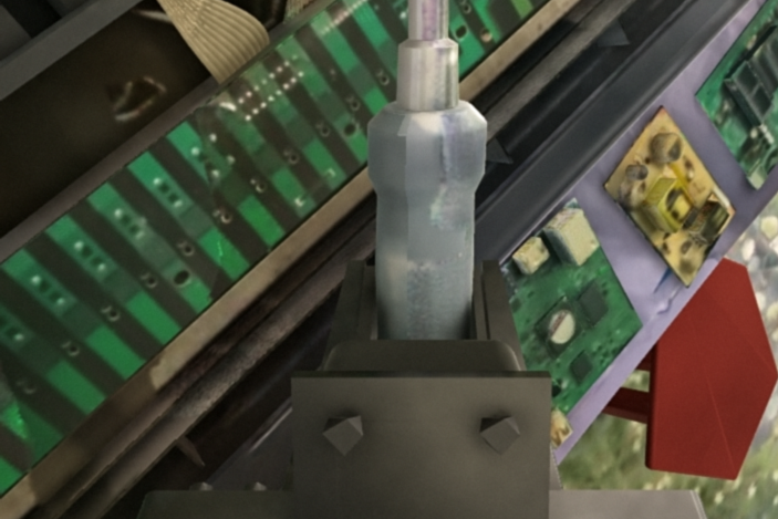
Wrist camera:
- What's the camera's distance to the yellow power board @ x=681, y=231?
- ~41.0 centimeters
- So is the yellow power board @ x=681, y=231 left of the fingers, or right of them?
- right
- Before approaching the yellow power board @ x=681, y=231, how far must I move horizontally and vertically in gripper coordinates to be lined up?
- right 14.5 centimeters, down 11.8 centimeters
